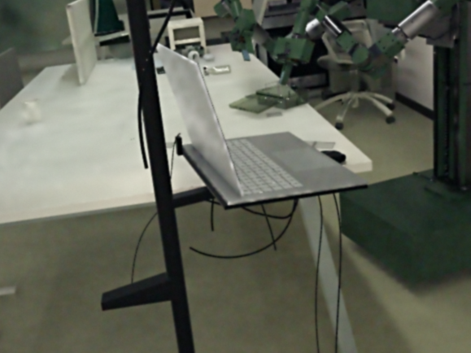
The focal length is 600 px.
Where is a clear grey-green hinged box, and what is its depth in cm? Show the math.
Location: (301, 96)
Edge pixels: (229, 105), (309, 93)
Apparent size = sqrt((309 - 229)**2 + (105 - 93)**2) = 81 px
Actual size ~ 27.6 cm
Distance = focal length * actual size / apparent size = 600 * 27.6 / 81 = 204.4 cm
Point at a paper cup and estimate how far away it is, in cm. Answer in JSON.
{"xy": [30, 107], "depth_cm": 227.1}
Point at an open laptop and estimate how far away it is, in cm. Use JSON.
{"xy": [249, 162], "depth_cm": 122.7}
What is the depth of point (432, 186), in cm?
249.0
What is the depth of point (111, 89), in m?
2.772
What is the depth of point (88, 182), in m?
1.562
